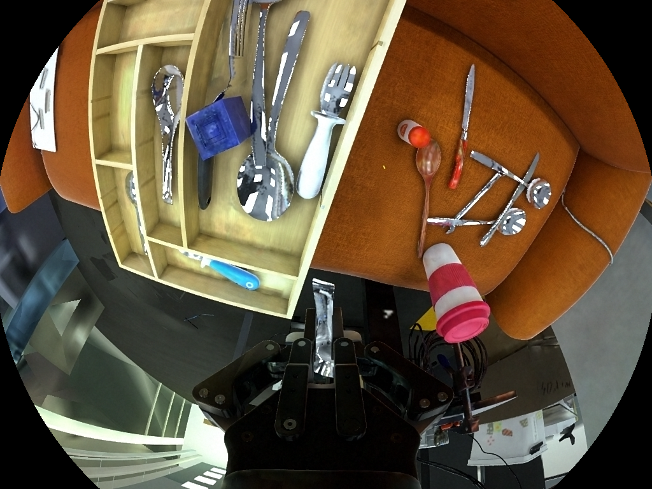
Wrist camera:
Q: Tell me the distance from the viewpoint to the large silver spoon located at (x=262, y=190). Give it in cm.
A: The camera is 23.0cm from the large silver spoon located at (x=262, y=190).
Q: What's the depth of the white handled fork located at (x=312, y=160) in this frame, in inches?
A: Maybe 7.9in.
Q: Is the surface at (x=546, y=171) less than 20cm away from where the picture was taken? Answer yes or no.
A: No
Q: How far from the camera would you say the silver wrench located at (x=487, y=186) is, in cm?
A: Approximately 32.7cm.
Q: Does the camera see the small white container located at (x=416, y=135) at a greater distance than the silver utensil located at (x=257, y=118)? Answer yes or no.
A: Yes
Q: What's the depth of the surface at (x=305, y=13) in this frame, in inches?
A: 4.9in, roughly.
